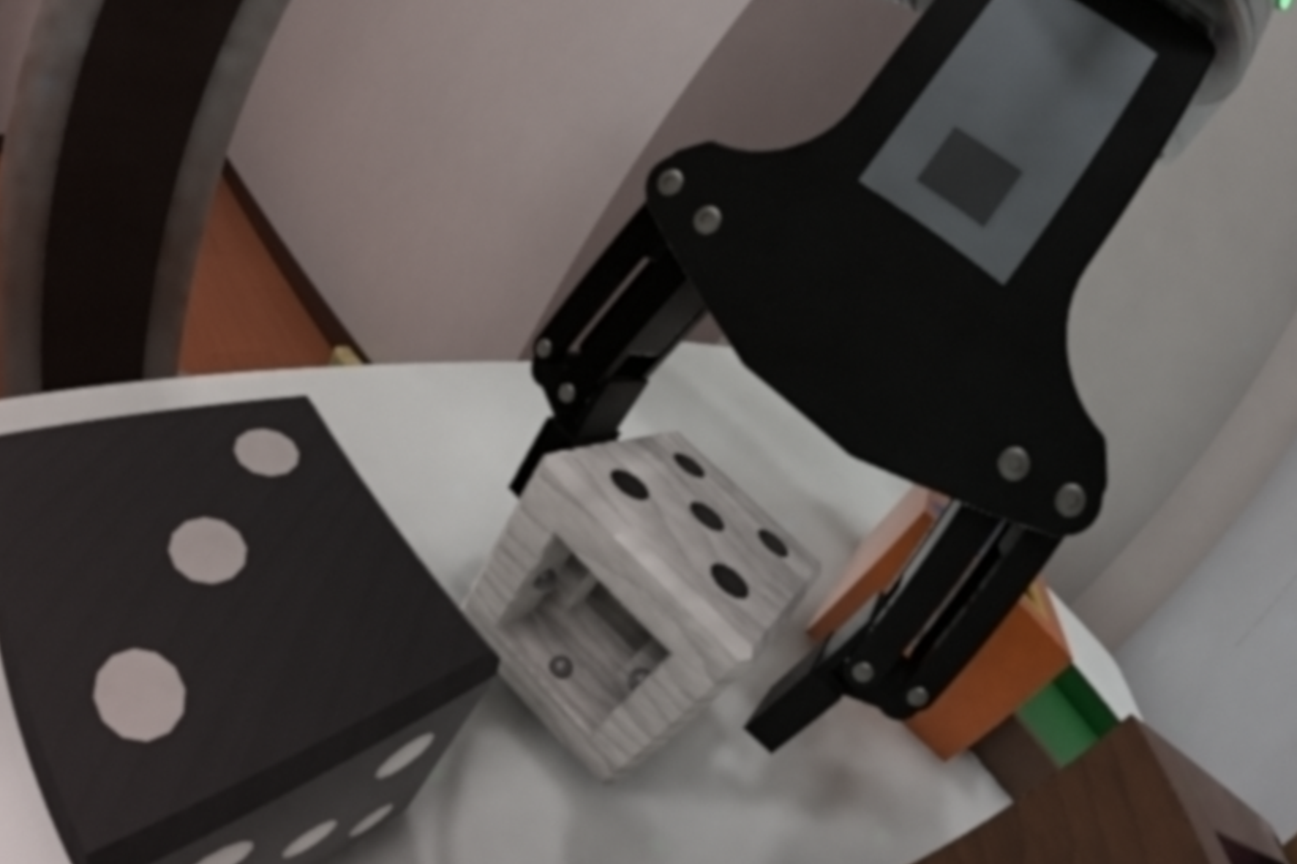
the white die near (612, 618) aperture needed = 6cm
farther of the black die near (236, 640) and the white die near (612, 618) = The white die
